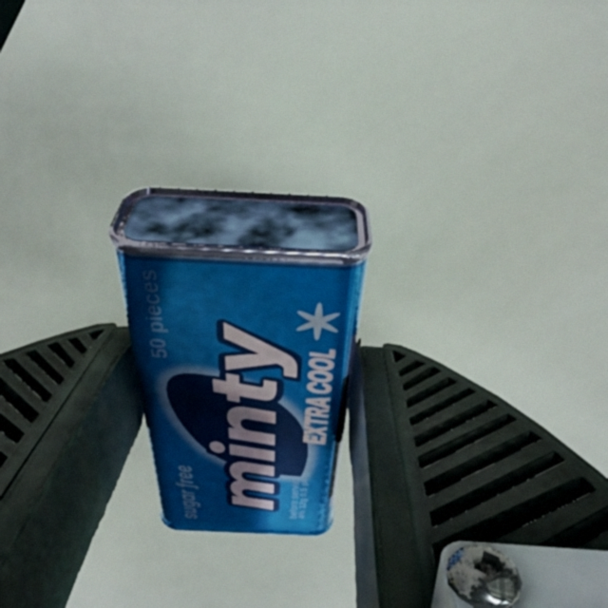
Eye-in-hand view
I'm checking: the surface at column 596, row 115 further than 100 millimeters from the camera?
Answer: Yes.
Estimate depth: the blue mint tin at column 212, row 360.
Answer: ~106 millimeters.
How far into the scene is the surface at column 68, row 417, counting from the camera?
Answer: ~93 millimeters.
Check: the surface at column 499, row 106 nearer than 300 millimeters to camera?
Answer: Yes.
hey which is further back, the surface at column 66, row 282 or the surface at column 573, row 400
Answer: The surface at column 573, row 400.
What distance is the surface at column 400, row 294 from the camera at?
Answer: ~216 millimeters.
